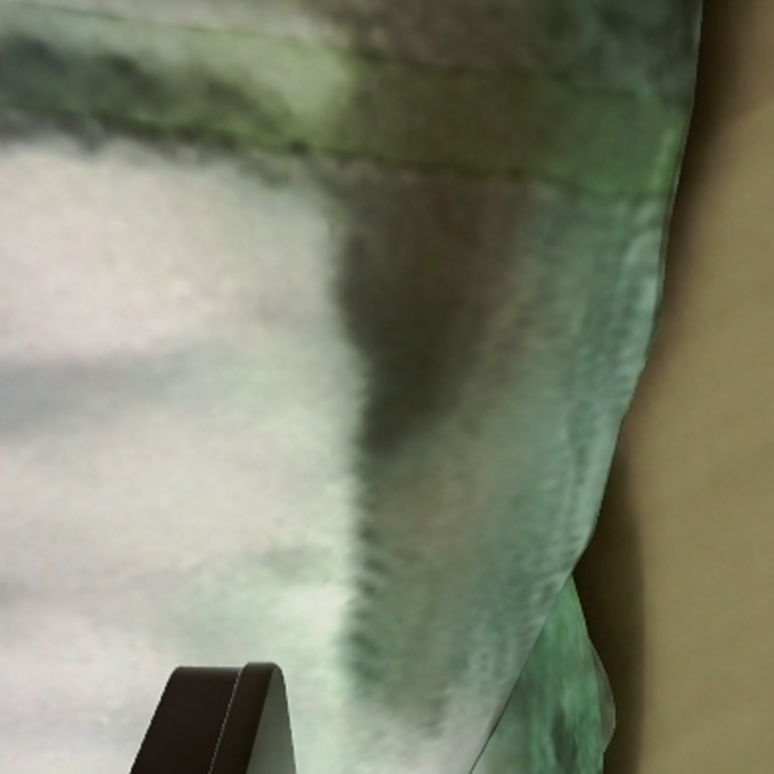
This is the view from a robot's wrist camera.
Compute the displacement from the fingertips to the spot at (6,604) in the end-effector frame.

left by 4.1 cm, up by 0.7 cm and forward by 0.8 cm

